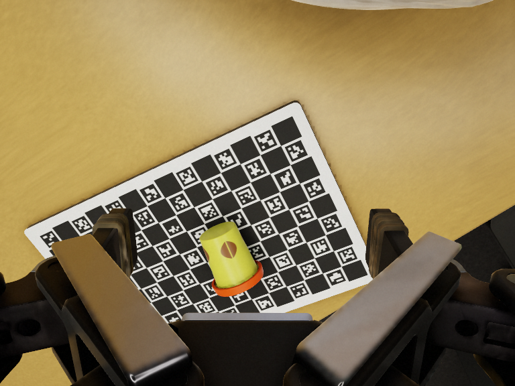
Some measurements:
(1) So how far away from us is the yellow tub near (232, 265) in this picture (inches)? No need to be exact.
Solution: It's about 16 inches away.
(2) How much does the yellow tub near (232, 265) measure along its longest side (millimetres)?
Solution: My estimate is 59 millimetres.
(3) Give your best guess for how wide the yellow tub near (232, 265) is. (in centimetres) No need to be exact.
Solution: 4 centimetres, roughly.
